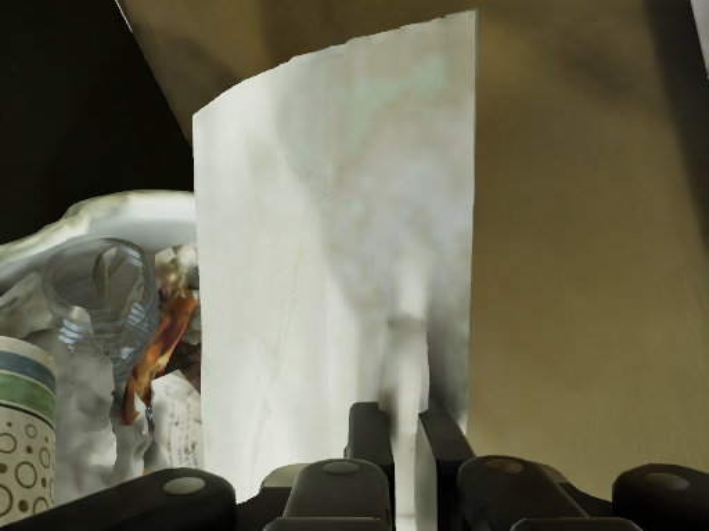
Question: Need to know the nearer one: the surface at (492,498) or the surface at (583,170).
Answer: surface at (492,498)

Question: Quick one: depth of the surface at (69,465), in inches? Digits only.
Answer: 13

Question: Could you estimate how far the surface at (81,43) is from the camera, in inches? Digits only.
Answer: 21

Question: What depth does the camera see the surface at (78,7) at, in inches? Digits only.
Answer: 21

Question: Taking depth into account, what's the distance between the surface at (20,2) and the surface at (81,43), in inches? Digits only.
Answer: 2

